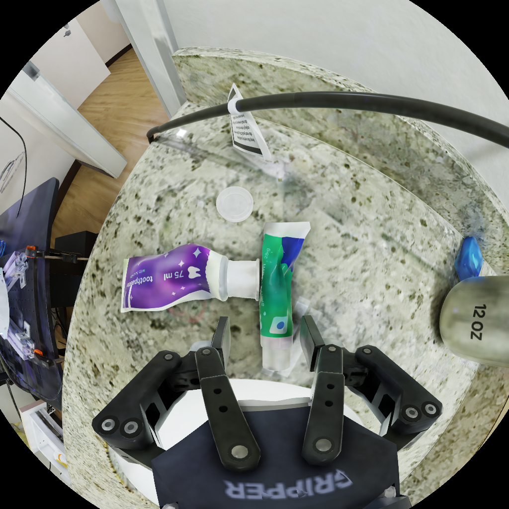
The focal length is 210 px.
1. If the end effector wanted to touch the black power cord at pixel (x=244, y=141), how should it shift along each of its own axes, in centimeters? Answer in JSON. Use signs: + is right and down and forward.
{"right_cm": -1.6, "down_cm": -13.8, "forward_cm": 3.7}
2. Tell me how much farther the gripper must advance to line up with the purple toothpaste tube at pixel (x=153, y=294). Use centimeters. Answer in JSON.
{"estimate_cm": 0.6}
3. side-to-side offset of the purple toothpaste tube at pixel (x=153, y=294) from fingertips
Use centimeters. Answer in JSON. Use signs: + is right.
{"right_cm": -8.6}
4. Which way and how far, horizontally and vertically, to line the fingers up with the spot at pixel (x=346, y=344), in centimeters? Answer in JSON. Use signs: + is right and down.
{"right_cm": 7.4, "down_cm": 3.0}
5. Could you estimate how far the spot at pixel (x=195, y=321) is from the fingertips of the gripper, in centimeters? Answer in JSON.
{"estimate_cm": 6.2}
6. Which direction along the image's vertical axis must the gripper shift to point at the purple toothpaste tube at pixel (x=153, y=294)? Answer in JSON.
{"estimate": "up"}
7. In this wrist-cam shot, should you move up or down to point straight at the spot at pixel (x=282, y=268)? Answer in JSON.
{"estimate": "up"}
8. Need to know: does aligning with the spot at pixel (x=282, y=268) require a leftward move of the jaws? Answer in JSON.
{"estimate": false}
